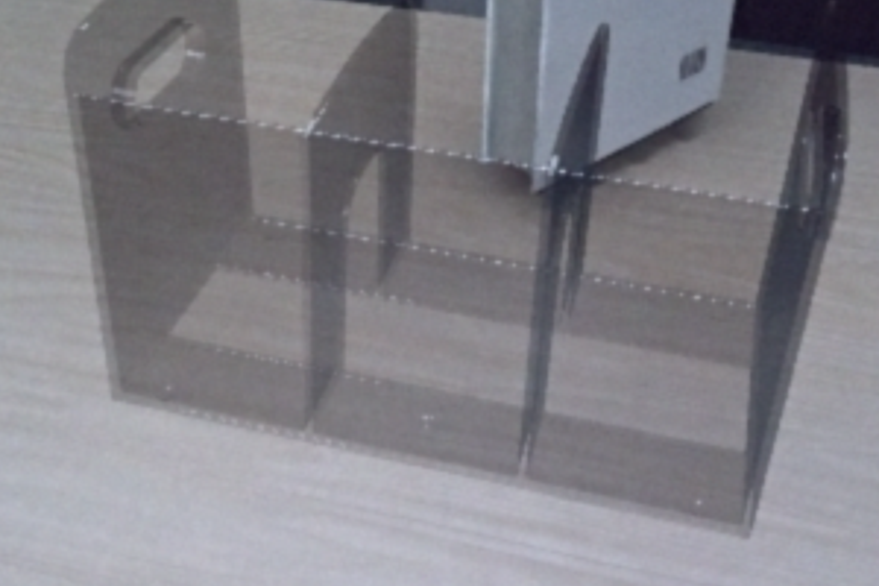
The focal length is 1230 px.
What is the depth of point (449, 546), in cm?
41.1
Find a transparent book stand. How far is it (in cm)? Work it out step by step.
Position in the image: (350, 350)
Edges: (79, 185), (819, 273)
Apparent size = sqrt((819 - 79)**2 + (273 - 185)**2) = 745 px
Actual size ~ 23.8 cm
Depth = focal length * actual size / apparent size = 1230 * 23.8 / 745 = 39.3 cm
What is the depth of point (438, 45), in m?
0.76
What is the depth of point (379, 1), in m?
2.53
